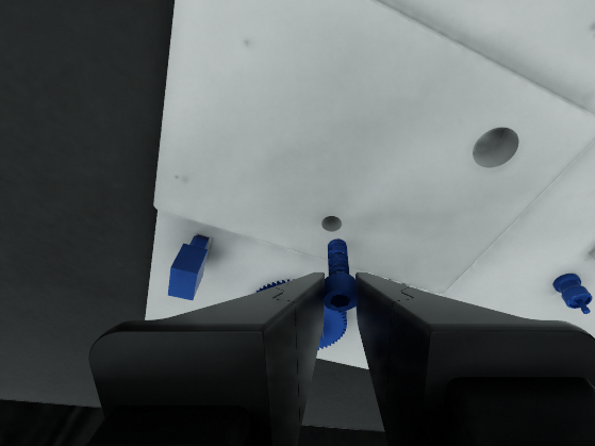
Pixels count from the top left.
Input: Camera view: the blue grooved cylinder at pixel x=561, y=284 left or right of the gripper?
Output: right
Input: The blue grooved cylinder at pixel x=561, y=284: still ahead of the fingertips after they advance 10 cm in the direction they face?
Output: no
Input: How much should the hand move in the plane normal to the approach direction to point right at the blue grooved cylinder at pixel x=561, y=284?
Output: right: 12.7 cm; down: 3.3 cm
